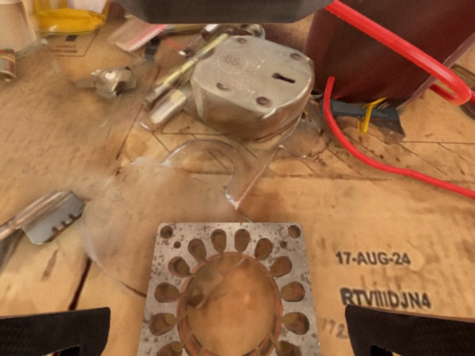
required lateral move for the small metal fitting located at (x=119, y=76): Left
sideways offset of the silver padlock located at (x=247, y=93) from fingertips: 0.009 meters to the right
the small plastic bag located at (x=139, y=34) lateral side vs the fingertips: Left
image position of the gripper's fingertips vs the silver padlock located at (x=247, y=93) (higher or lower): Lower
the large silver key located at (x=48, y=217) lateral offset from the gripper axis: 0.107 meters to the left
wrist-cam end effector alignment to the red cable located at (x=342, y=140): 0.073 meters to the right and 0.088 meters up
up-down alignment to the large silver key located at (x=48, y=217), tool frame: 0.039 meters up
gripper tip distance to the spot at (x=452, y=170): 0.172 meters
